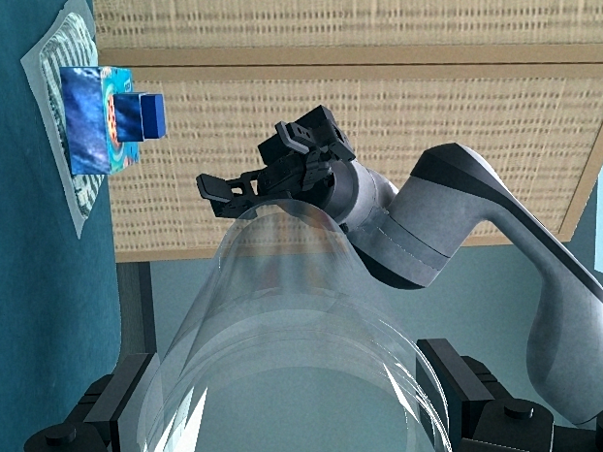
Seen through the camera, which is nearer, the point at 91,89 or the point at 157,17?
the point at 91,89

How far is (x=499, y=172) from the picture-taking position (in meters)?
1.219

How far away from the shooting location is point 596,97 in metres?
1.100

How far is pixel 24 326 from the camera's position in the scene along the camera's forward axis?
2.003 ft

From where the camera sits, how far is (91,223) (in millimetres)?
838

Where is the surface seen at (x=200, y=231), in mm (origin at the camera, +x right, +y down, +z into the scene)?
(-230, 12, 1296)

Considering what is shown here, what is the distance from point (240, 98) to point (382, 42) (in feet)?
0.962

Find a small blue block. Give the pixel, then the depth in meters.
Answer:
[145, 117], 0.761 meters

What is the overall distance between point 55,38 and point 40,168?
0.168m

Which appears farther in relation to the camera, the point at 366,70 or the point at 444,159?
the point at 366,70

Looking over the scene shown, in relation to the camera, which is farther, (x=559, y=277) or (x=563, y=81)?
(x=563, y=81)

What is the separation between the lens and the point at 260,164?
120.8 cm

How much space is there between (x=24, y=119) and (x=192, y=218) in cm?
65.7

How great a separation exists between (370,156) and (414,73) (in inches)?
7.74

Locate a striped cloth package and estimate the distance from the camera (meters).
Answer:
[65,30], 0.734 meters

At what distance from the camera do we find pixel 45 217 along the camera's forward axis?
67.5 centimetres

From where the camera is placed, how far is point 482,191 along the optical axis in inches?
24.38

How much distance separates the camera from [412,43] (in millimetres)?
1069

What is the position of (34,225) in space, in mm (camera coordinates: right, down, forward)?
(-302, -1, 645)
